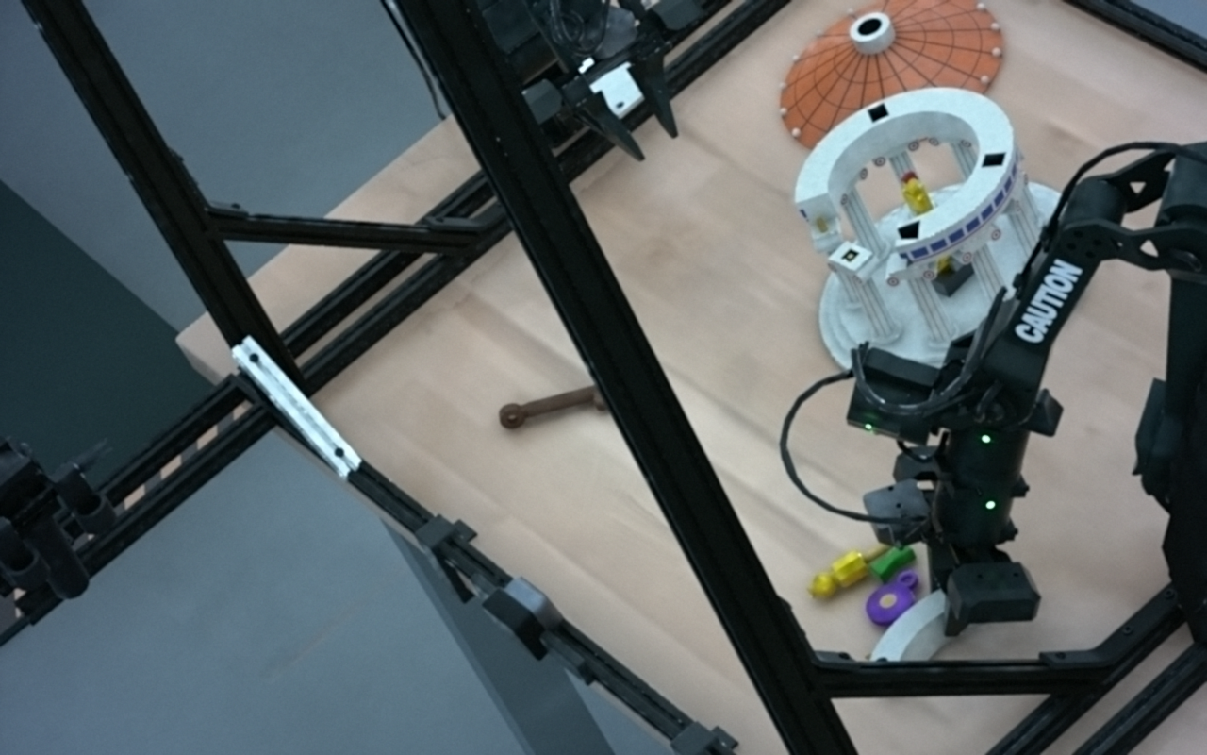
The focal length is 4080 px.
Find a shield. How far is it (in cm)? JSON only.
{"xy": [883, 604], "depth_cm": 312.1}
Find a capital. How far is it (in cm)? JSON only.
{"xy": [868, 263], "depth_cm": 325.2}
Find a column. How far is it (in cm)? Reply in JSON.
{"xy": [887, 329], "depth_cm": 330.4}
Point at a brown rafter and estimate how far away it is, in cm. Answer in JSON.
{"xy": [584, 393], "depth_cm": 341.8}
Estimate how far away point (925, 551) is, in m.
3.158
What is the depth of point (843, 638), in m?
3.127
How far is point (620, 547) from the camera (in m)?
3.292
